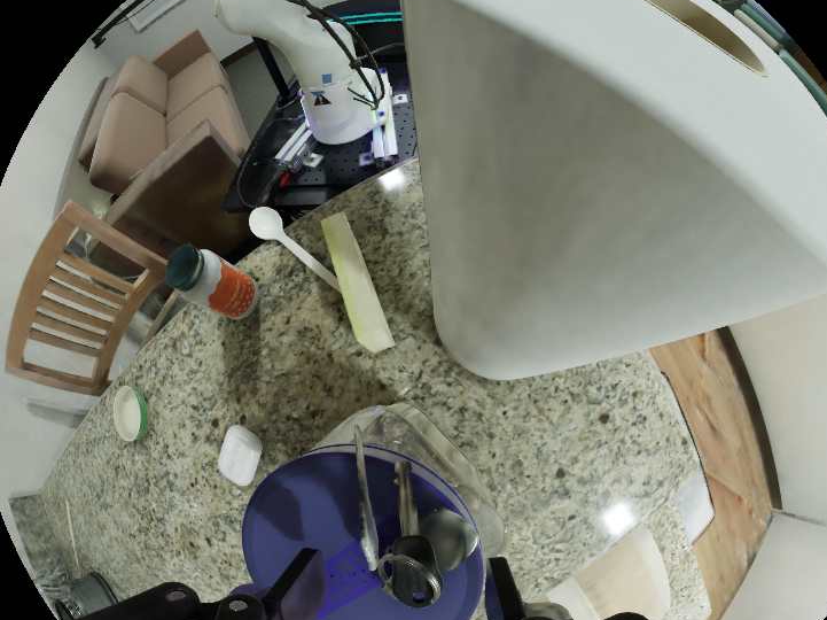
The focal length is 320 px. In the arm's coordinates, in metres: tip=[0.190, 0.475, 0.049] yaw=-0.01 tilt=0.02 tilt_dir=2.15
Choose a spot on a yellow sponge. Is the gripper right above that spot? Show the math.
Yellow sponge: at (341, 250)
Going straight down, the gripper lands at: (402, 570)
Gap right in the image: about -0.067 m
Gap up in the image: about 0.180 m
Image right, in the arm's axes = (cos(yaw), sin(yaw)) = (cos(-0.01), sin(-0.01)) = (1.000, -0.010)
Image up, in the arm's axes = (-sin(yaw), cos(yaw)) = (0.010, 1.000)
Move = gap right * image right + gap up * image up = -0.067 * (1.000, -0.010) + 0.180 * (0.010, 1.000) = (-0.065, 0.181) m
New position = tip + move = (0.190, 0.475) + (-0.065, 0.181) = (0.125, 0.656) m
Length of the move = sqrt((-0.065)^2 + 0.181^2) = 0.192 m
Lined up (within 0.02 m)? 0.192 >= 0.02, so no
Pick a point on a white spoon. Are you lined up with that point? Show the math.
White spoon: at (266, 217)
Going straight down, the gripper lands at: (402, 570)
Gap right in the image: about -0.194 m
Gap up in the image: about 0.267 m
Image right, in the arm's axes = (cos(yaw), sin(yaw)) = (cos(-0.01), sin(-0.01)) = (1.000, -0.010)
Image up, in the arm's axes = (-sin(yaw), cos(yaw)) = (0.010, 1.000)
Move = gap right * image right + gap up * image up = -0.194 * (1.000, -0.010) + 0.267 * (0.010, 1.000) = (-0.191, 0.269) m
New position = tip + move = (0.190, 0.475) + (-0.191, 0.269) = (-0.001, 0.744) m
Length of the move = sqrt((-0.191)^2 + 0.269^2) = 0.330 m
Lined up (within 0.02 m)? 0.330 >= 0.02, so no
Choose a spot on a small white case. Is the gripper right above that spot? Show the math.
Small white case: at (248, 454)
Going straight down, the gripper lands at: (402, 570)
Gap right in the image: about -0.176 m
Gap up in the image: about 0.004 m
Image right, in the arm's axes = (cos(yaw), sin(yaw)) = (cos(-0.01), sin(-0.01)) = (1.000, -0.010)
Image up, in the arm's axes = (-sin(yaw), cos(yaw)) = (0.010, 1.000)
Move = gap right * image right + gap up * image up = -0.176 * (1.000, -0.010) + 0.004 * (0.010, 1.000) = (-0.176, 0.006) m
New position = tip + move = (0.190, 0.475) + (-0.176, 0.006) = (0.014, 0.481) m
Length of the move = sqrt((-0.176)^2 + 0.006^2) = 0.176 m
Lined up (within 0.02 m)? 0.176 >= 0.02, so no
